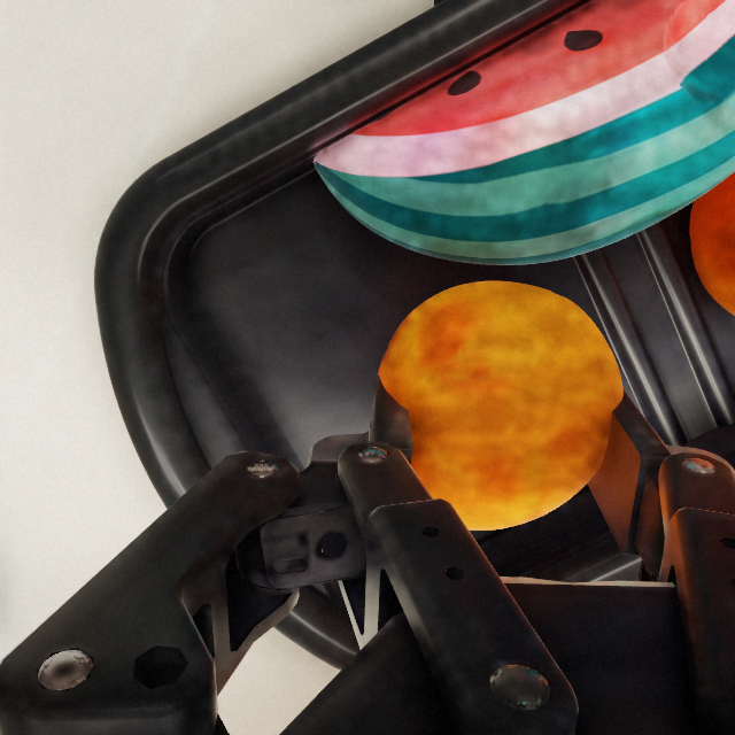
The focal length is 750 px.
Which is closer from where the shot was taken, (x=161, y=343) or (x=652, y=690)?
(x=652, y=690)

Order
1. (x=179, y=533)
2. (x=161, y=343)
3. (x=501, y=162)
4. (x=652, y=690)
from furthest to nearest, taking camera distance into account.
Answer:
(x=161, y=343) > (x=501, y=162) > (x=179, y=533) > (x=652, y=690)

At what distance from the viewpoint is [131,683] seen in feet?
0.26

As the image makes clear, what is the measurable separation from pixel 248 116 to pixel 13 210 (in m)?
0.08

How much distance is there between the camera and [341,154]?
170 mm

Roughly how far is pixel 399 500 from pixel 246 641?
0.03 meters

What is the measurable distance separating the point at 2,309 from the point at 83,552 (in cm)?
7.6

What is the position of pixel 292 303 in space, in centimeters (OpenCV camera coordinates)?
(-2.1, -1.8, 20.6)

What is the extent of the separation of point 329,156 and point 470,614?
11.9cm

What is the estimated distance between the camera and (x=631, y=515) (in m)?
0.14

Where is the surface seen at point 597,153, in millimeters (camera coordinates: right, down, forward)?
(46, -43, 150)

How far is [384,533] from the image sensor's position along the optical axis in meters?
0.10

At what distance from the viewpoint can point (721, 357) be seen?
8.44 inches

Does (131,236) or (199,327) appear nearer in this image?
(131,236)

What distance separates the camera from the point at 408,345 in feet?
0.51

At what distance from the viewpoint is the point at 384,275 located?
20.5 centimetres

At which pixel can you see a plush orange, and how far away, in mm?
(501, 422), 142 mm

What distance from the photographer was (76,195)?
0.20m
